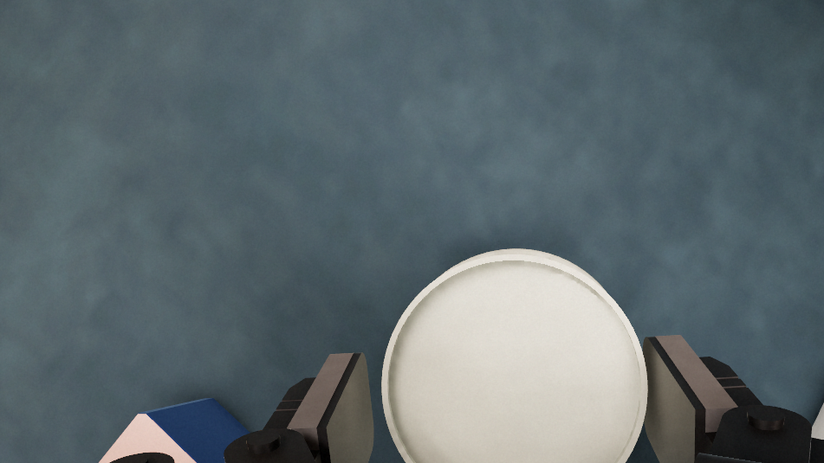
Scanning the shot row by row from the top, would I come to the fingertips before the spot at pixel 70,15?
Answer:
Nope.
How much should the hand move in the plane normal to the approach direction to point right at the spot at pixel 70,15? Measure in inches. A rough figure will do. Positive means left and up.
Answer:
[6, 3]
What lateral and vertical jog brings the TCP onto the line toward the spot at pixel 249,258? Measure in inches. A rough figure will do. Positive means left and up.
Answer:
[3, 0]
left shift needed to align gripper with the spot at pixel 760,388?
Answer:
Nope.
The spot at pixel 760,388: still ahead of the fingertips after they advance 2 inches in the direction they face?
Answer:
Yep.
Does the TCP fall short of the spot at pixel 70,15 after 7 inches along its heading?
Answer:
Nope.
